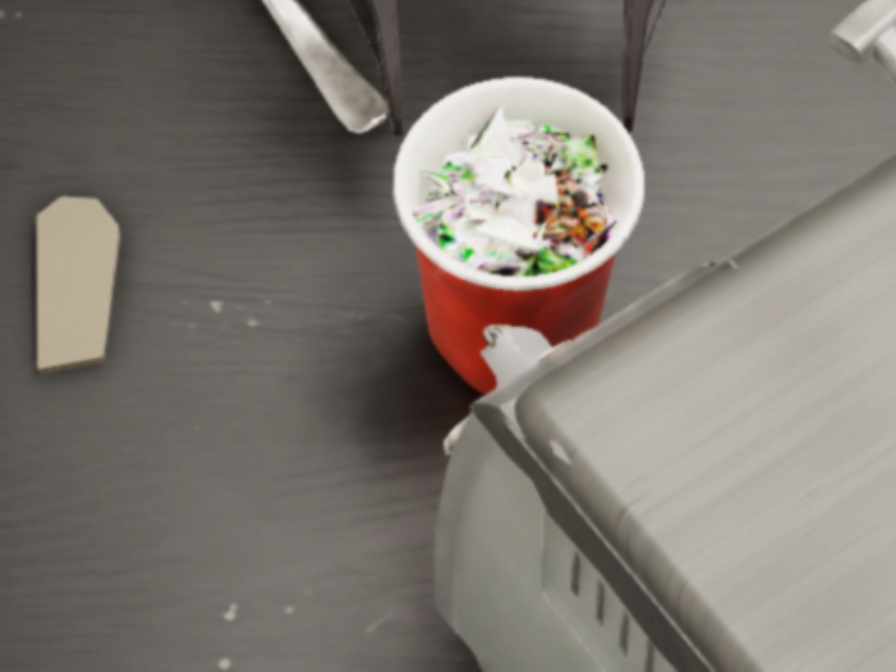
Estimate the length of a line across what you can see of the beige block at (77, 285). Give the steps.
Physical size ≈ 2.6 cm
Opposite edges: (36, 285), (112, 285)
Apparent size = 112 − 36 = 76 px
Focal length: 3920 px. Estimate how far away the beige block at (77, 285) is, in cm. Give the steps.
Depth = focal length × physical size ÷ apparent size = 3920 × 2.6 ÷ 76 = 134.1 cm
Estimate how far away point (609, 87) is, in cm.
137.6
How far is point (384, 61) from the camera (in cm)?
129.6
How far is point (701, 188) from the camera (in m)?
1.355
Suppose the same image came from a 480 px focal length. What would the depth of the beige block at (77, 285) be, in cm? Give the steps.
Depth = focal length × physical size ÷ apparent size = 480 × 2.6 ÷ 76 = 16.4 cm
